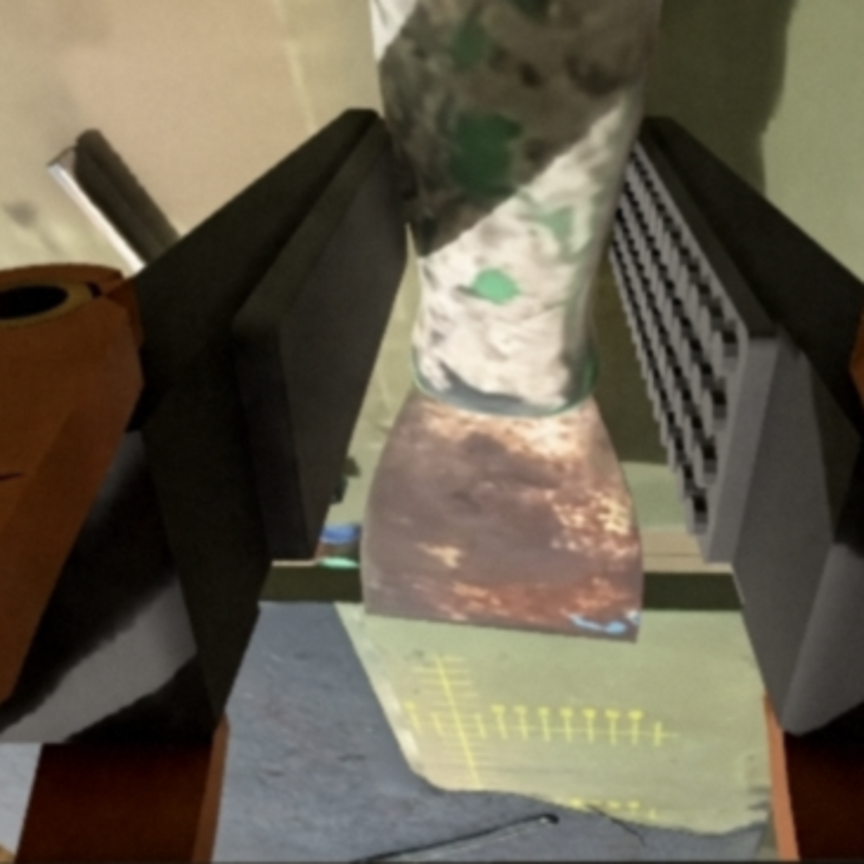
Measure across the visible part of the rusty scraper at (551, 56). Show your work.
True size ≈ 3.1 cm
Edge pixels: (376, 56), (653, 56)
Apparent size = 653 − 376 = 277 px
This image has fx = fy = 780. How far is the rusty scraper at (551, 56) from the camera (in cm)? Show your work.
Depth = focal length × true size ÷ apparent size = 780 × 3.1 ÷ 277 = 8.7 cm
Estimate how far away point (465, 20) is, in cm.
7.9
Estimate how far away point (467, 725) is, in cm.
35.8
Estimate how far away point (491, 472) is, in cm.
15.3
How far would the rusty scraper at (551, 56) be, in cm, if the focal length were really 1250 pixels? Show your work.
Depth = focal length × true size ÷ apparent size = 1250 × 3.1 ÷ 277 = 14.0 cm
